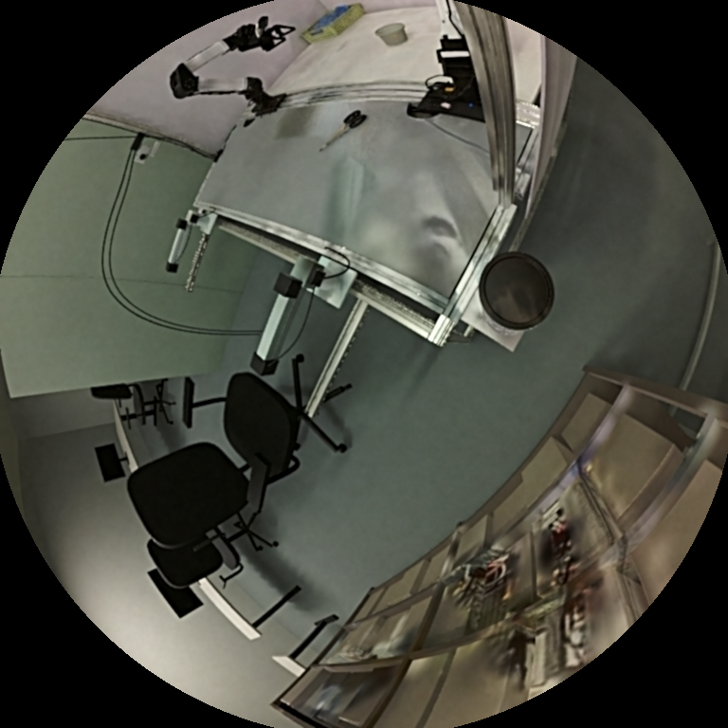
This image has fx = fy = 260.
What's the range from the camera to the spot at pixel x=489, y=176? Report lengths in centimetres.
34.7
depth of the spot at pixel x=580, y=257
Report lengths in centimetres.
81.4
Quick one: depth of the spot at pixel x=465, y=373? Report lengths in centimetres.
112.6
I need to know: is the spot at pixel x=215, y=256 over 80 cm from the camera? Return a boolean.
True
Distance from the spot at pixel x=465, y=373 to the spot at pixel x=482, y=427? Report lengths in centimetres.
27.1
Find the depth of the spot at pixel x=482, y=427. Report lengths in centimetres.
110.1
